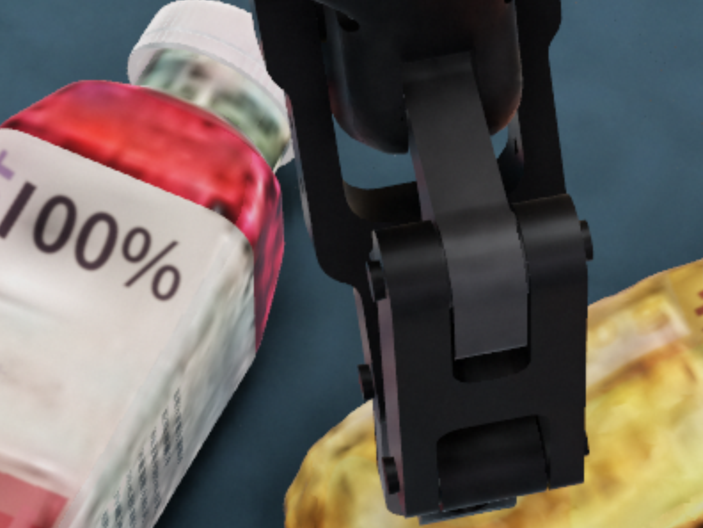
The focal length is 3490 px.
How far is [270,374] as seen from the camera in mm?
710

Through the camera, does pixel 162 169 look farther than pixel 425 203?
Yes

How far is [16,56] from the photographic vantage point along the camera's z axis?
75.3cm

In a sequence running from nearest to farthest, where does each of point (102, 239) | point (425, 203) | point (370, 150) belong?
point (425, 203)
point (102, 239)
point (370, 150)

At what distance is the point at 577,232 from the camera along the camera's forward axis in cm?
41.6

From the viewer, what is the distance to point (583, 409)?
44.4 centimetres

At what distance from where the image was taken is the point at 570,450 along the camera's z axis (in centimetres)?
45.2

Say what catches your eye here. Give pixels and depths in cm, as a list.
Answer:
- red juice bottle (18, 521): 63.0 cm

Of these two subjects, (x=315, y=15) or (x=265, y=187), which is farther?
(x=265, y=187)

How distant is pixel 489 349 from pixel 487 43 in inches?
1.47

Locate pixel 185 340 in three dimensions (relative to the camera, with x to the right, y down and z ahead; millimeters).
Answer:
(-31, 14, 654)

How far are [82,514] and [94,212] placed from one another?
6.2 cm

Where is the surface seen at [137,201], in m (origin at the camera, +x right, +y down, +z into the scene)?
(-0.041, -0.012, 0.665)

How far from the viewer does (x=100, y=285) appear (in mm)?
656

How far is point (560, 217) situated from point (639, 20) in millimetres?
340

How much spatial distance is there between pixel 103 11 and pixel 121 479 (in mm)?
149

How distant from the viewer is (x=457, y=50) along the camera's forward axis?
1.403 feet

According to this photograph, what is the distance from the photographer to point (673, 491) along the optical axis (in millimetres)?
654
